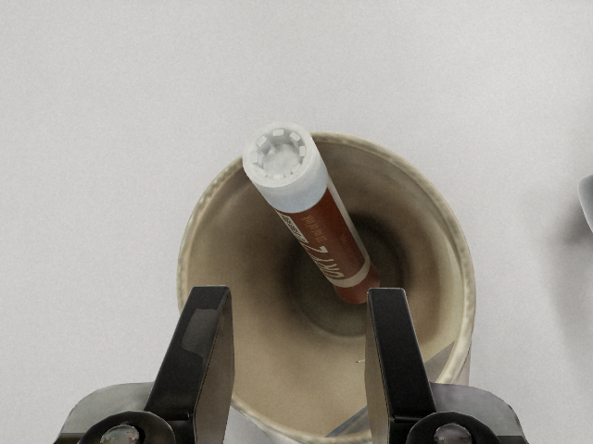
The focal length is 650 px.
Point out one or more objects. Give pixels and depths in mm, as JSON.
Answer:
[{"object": "marker", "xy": [285, 175], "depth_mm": 162}]

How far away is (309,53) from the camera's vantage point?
281 mm

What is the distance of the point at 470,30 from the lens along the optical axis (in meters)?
0.272

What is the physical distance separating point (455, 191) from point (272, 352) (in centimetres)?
10.4

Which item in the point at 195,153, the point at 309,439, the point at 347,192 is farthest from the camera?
the point at 195,153

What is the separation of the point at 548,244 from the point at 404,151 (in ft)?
0.230

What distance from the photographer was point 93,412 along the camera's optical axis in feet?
0.310

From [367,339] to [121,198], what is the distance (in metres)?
0.192

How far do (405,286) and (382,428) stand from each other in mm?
171

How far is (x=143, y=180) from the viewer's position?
289 millimetres

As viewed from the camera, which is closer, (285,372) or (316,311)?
(285,372)

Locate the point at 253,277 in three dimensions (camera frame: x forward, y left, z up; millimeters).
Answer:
(238, 16, -20)

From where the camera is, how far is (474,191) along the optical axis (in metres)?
0.268

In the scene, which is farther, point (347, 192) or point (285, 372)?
point (347, 192)

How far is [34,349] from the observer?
0.291 metres

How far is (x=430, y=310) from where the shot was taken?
22.1cm

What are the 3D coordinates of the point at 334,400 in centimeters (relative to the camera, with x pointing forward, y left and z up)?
(20.3, -1.2, -5.6)

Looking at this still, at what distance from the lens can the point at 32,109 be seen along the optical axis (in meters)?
0.298
